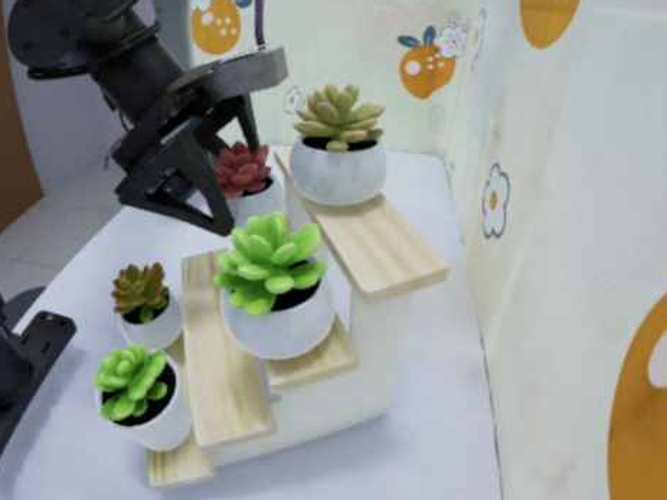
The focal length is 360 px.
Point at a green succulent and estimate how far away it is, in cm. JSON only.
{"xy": [260, 309], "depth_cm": 16.0}
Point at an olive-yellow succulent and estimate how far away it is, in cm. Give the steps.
Position in the image: (334, 173)
Opposite edges: (293, 143), (382, 143)
Size in pixels = 382 - 293 = 89 px
Real size: about 5.4 cm
Distance = focal length * real size / size in pixels = 360 * 5.4 / 89 = 21.8 cm
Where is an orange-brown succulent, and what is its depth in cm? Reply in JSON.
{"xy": [137, 294], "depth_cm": 26.7}
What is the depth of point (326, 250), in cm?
36.4
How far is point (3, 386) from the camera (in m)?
0.20
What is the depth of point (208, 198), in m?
0.22
